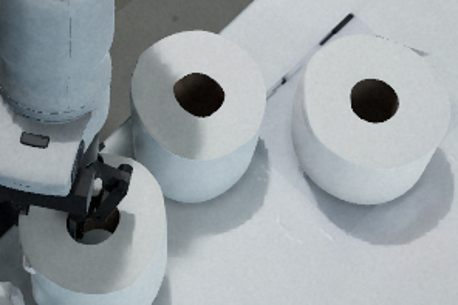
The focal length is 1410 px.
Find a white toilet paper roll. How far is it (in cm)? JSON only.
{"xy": [184, 167], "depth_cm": 127.2}
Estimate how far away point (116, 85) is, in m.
2.204
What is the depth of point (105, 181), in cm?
115.3
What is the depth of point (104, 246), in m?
1.188
